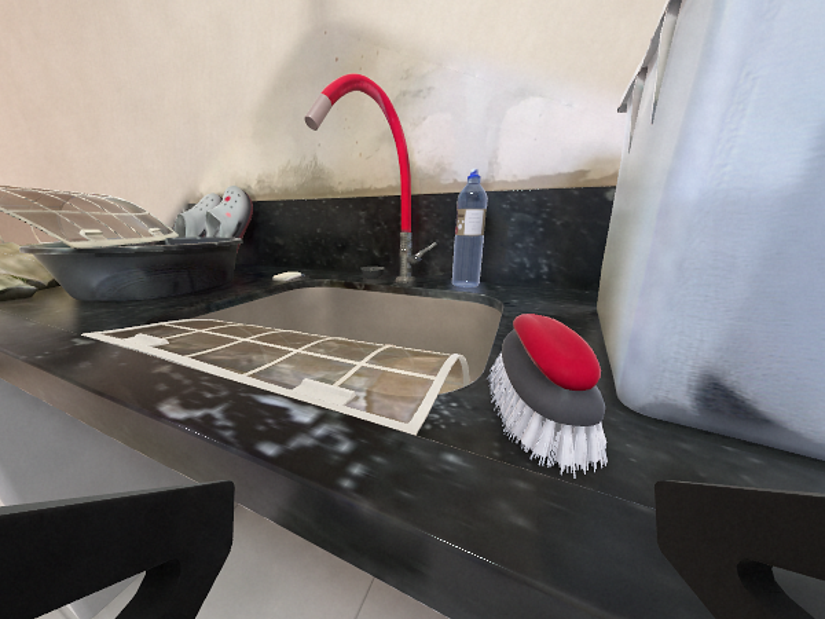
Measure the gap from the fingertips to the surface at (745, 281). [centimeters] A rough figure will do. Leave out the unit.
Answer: 21
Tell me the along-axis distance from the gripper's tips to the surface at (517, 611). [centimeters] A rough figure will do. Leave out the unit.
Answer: 4
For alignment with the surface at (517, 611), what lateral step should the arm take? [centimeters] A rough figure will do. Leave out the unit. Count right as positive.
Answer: +3
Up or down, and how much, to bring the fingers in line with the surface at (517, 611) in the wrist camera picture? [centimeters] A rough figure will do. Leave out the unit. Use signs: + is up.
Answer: -6
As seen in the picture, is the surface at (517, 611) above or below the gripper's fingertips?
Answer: below
